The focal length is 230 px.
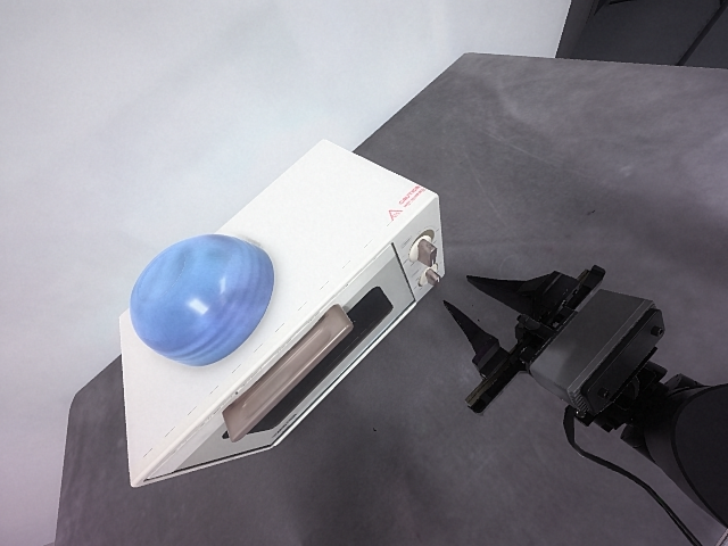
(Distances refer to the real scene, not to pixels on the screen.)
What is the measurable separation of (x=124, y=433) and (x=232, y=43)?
74.7cm

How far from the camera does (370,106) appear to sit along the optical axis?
0.60 metres

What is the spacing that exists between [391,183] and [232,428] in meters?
0.26

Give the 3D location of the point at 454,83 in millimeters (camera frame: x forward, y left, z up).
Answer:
(630, -244, 511)

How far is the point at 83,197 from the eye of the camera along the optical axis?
0.39m

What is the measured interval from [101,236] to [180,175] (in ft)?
0.58

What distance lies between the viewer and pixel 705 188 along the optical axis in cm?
32.5

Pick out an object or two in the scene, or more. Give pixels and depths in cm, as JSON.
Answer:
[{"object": "cream toaster oven", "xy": [338, 232], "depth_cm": 23.4}, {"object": "blue bowl", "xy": [207, 308], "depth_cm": 18.5}]

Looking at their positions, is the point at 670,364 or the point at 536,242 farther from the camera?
the point at 536,242

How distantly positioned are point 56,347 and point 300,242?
64.7 cm

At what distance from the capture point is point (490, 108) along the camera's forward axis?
53.9 centimetres

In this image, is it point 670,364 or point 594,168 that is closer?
point 670,364

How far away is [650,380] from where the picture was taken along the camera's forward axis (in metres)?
0.14

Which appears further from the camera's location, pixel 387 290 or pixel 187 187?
pixel 187 187

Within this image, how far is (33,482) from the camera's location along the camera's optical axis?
63.2cm

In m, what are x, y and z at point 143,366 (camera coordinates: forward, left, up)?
(0.239, 0.225, -0.096)

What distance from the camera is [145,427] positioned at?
204mm

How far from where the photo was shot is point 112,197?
1.332 feet
